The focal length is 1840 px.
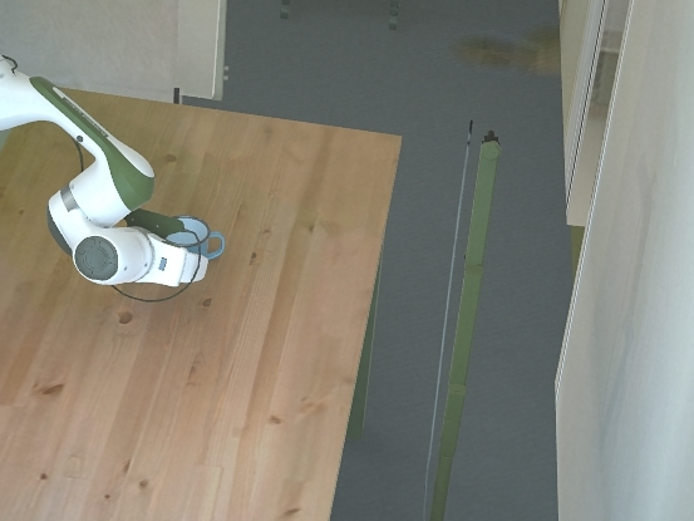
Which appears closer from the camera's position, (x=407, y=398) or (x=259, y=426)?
(x=259, y=426)

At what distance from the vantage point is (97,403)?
114.46 inches

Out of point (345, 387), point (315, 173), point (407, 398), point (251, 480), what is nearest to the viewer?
point (251, 480)

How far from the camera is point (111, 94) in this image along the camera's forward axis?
142.97 inches

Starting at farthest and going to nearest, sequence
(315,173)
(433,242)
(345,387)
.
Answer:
(433,242)
(315,173)
(345,387)

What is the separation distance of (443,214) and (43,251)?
1.674 metres

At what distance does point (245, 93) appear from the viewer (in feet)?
16.650

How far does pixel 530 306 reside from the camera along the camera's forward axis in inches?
173.62

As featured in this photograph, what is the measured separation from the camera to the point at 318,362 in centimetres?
303.0

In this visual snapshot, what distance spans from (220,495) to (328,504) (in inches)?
6.42

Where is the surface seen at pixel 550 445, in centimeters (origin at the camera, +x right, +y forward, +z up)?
(44.3, 402.6, -40.3)

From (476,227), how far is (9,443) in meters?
0.790

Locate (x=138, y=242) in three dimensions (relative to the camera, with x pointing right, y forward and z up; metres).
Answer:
(-0.326, 2.873, 0.028)

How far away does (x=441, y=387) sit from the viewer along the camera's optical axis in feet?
13.618

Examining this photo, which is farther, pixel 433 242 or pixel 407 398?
pixel 433 242

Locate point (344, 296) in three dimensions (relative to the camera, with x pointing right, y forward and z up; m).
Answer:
(-0.004, 3.173, -0.063)

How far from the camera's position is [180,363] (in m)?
3.000

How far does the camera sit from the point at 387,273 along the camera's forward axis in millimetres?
4473

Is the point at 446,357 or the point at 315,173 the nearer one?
the point at 315,173

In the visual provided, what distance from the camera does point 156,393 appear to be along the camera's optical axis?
9.636 ft

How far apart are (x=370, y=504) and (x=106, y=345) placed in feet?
3.281

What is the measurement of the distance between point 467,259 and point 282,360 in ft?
1.262

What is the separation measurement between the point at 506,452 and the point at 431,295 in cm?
55.4
